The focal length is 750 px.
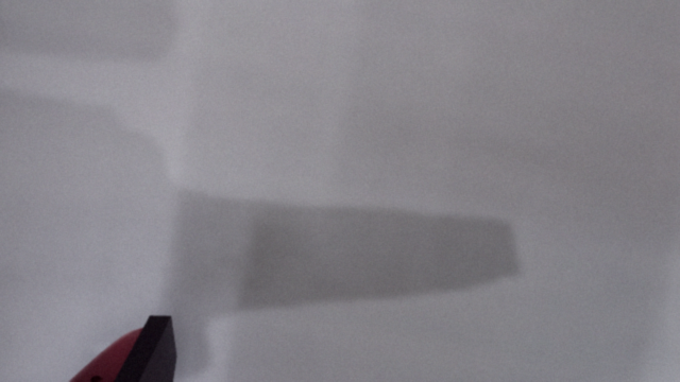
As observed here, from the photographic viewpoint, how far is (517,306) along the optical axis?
0.477 feet

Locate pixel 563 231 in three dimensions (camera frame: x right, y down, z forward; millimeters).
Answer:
(43, 8, 145)

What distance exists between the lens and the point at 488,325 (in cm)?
14.6

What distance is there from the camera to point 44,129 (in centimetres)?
14.1

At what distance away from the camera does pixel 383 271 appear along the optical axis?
0.474 feet

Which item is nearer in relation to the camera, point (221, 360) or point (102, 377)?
point (102, 377)

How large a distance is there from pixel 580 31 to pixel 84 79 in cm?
9.5

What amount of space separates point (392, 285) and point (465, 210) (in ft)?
0.067

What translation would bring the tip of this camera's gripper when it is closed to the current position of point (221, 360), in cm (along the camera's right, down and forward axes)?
(-0.9, 1.0, 2.5)

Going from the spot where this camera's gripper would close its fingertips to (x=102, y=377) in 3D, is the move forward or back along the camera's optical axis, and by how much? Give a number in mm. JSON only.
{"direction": "back", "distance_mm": 17}

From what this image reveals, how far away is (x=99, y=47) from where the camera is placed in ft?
0.461

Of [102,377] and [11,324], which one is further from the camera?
[11,324]

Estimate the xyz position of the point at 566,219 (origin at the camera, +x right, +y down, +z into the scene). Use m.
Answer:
(0.044, 0.005, 0.145)

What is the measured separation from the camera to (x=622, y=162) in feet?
0.472

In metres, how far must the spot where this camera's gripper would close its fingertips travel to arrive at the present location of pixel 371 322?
0.032

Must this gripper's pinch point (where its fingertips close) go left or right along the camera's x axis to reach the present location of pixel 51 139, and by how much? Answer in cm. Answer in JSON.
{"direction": "left", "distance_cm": 4.1}

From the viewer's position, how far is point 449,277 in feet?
0.475

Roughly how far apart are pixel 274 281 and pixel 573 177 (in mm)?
61

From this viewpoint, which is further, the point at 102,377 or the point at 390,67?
the point at 390,67

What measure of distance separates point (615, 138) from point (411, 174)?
0.040m

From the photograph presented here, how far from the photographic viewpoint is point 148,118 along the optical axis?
142 millimetres

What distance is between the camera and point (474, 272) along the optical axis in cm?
14.5

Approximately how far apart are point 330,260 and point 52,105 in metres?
0.061

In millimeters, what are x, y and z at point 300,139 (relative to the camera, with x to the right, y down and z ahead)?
(-8, -10, 142)

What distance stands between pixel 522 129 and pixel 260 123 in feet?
0.164
